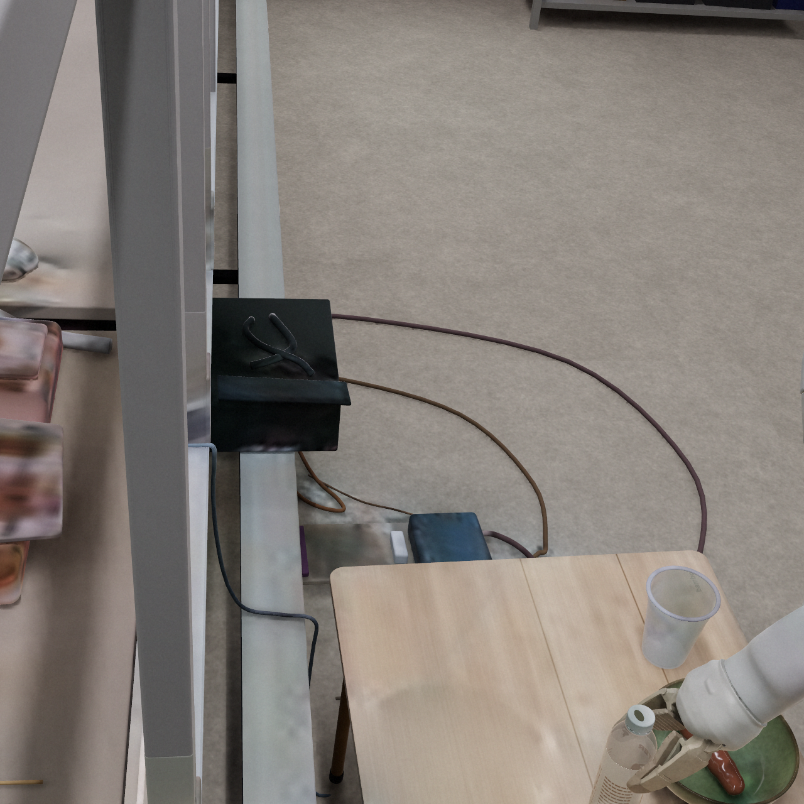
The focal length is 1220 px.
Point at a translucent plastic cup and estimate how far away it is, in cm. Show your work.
Pixel: (688, 603)
Edge pixels: (678, 667), (685, 567)
Apparent span = √((685 - 678)² + (667 - 567)²) = 100 px
Physical span ≈ 14.4 cm
Distance from the camera = focal length · physical span / apparent span = 1220 · 14.4 / 100 = 175.7 cm
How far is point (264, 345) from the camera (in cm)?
208.2
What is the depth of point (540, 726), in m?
1.638
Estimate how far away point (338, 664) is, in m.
2.261
